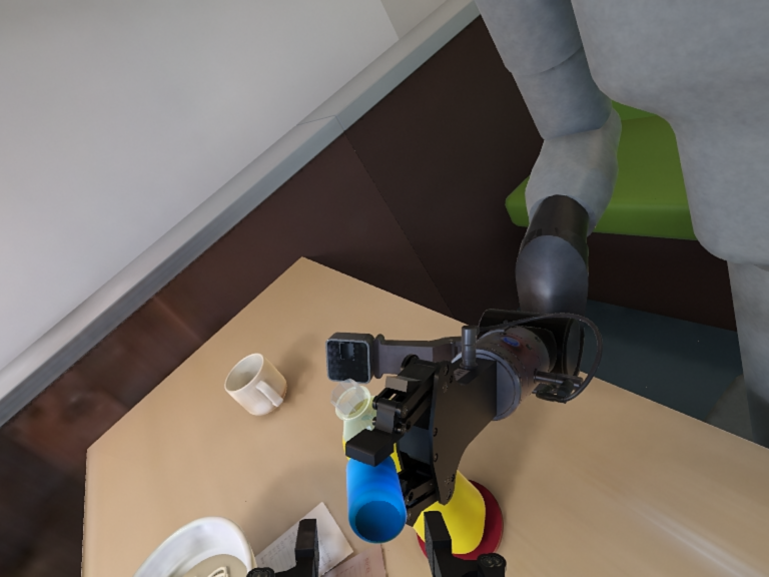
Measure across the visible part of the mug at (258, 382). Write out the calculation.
Real size ≈ 8.3 cm
Endpoints: (239, 403), (274, 367)
Size in pixels = √((274 − 239)² + (403 − 367)²) = 50 px
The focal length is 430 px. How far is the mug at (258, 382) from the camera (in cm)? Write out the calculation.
Distance from the camera = focal length × real size / size in pixels = 430 × 8.3 / 50 = 71.4 cm
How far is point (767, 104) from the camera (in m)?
0.26
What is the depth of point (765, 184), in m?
0.29
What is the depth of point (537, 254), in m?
0.46
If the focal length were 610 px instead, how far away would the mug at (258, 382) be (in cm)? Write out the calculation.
Distance from the camera = focal length × real size / size in pixels = 610 × 8.3 / 50 = 101.3 cm
